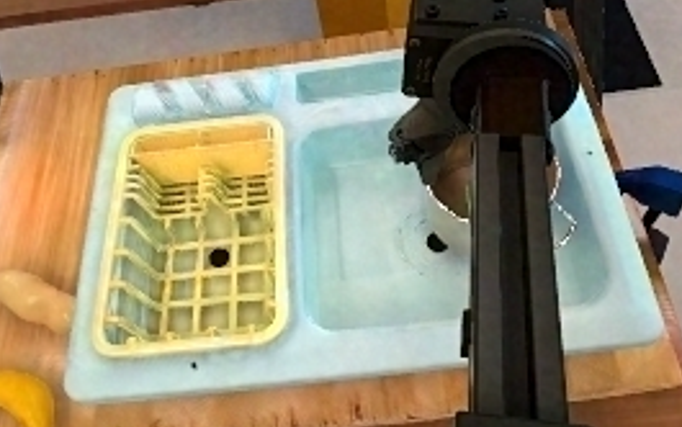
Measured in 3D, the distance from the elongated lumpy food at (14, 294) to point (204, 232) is 163 mm.
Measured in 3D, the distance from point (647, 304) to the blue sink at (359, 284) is 200 mm.
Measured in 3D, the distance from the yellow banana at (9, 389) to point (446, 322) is 329 mm.
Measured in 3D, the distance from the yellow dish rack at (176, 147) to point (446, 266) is 236 mm.
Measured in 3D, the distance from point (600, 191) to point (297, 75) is 254 mm.
